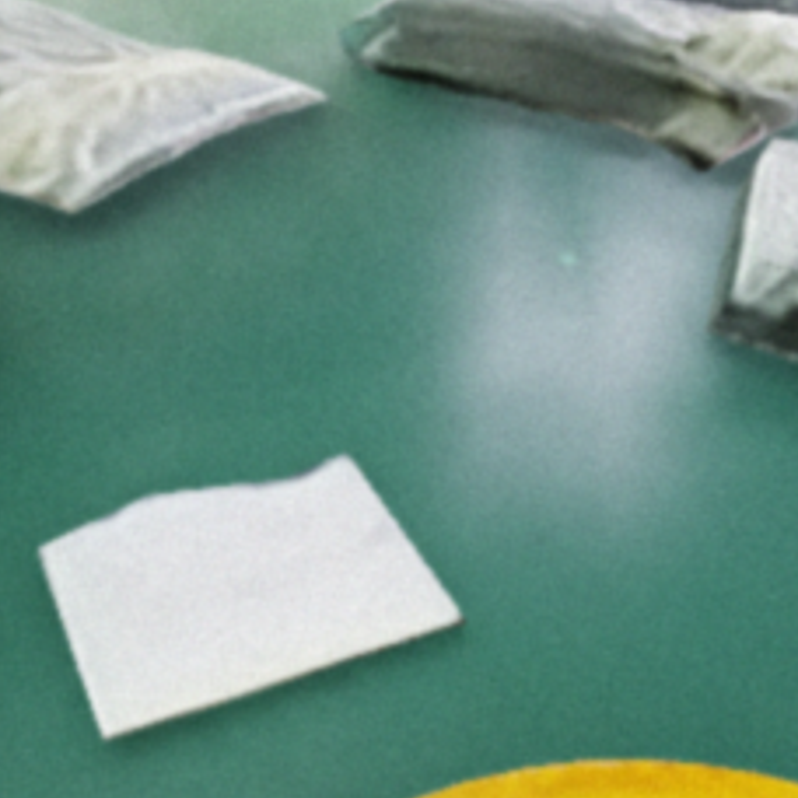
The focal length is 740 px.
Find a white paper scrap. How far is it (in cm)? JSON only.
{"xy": [274, 586], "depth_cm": 12.9}
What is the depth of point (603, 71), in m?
0.319
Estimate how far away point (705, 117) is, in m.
0.312
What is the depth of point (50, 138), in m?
0.215
